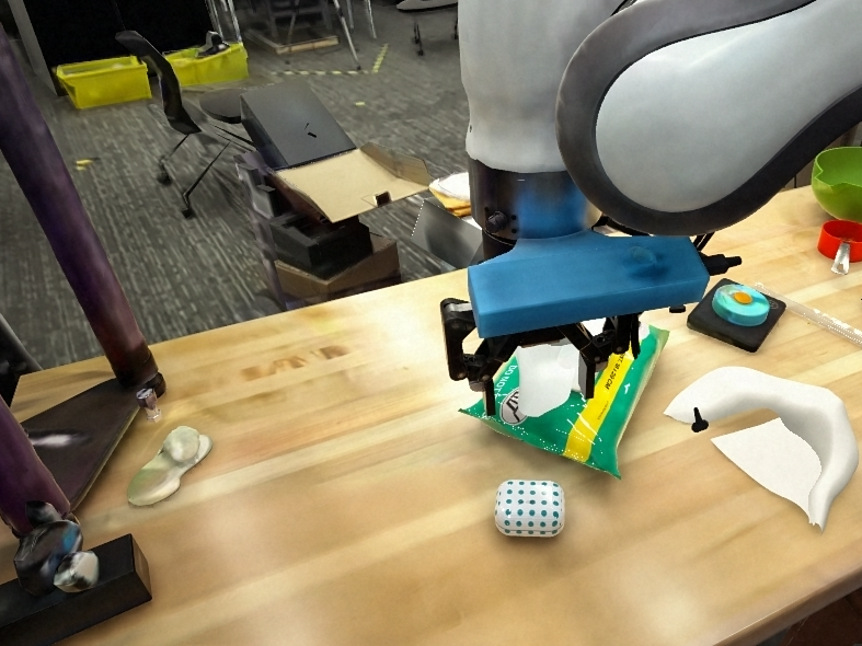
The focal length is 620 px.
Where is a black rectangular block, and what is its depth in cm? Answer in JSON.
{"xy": [61, 604], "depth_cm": 46.0}
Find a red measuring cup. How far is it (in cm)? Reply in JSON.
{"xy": [843, 251], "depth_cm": 88.9}
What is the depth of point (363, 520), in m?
0.563
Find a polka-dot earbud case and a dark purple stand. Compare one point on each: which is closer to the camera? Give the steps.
Polka-dot earbud case: pixel (544, 502), depth: about 53.9 cm
Dark purple stand: pixel (77, 430), depth: about 62.8 cm
Compare the depths: 53.9 < 62.8
Answer: polka-dot earbud case
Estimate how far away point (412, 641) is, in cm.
47.2
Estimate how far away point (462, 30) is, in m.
0.334
